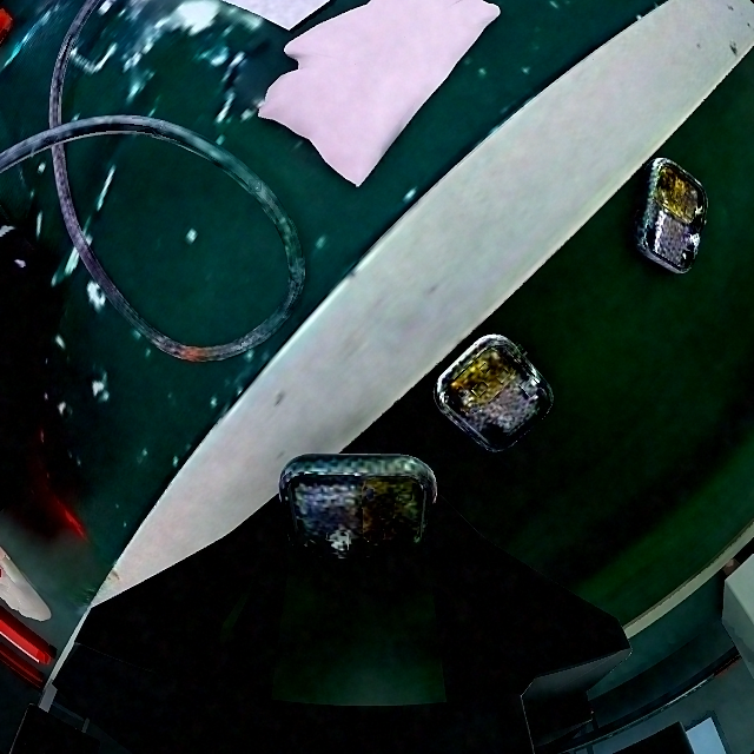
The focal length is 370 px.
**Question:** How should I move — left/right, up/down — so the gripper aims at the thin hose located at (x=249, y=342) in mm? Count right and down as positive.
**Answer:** [-40, -46]

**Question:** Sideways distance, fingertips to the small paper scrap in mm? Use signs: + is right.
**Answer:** -4

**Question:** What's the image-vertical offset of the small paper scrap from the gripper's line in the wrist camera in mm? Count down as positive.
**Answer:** -135

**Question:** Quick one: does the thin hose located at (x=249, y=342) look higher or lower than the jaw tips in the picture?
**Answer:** higher

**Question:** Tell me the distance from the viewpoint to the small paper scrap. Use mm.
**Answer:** 94

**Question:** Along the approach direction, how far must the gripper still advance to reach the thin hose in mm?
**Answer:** 35

